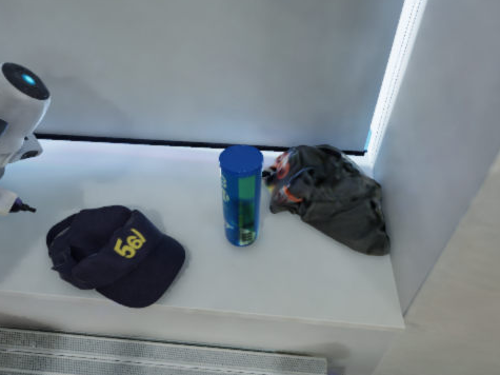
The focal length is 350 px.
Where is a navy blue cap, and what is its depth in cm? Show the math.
Position in the image: (141, 272)
Endpoints: (95, 288), (134, 209)
Apparent size = sqrt((134 - 95)^2 + (288 - 209)^2) = 88 px
Physical size ≈ 15.5 cm
Distance = focal length * physical size / apparent size = 350 * 15.5 / 88 = 61.6 cm
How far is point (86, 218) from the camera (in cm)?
70.7
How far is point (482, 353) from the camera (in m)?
0.697
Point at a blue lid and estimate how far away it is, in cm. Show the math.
Position in the image: (230, 164)
Endpoints: (218, 161), (264, 161)
Apparent size = 264 - 218 = 46 px
Physical size ≈ 7.8 cm
Distance = focal length * physical size / apparent size = 350 * 7.8 / 46 = 59.3 cm
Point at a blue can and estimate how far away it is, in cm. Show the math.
Position in the image: (239, 202)
Endpoints: (222, 207), (260, 207)
Apparent size = 260 - 222 = 38 px
Physical size ≈ 7.3 cm
Distance = focal length * physical size / apparent size = 350 * 7.3 / 38 = 67.2 cm
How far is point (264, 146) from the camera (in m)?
0.911
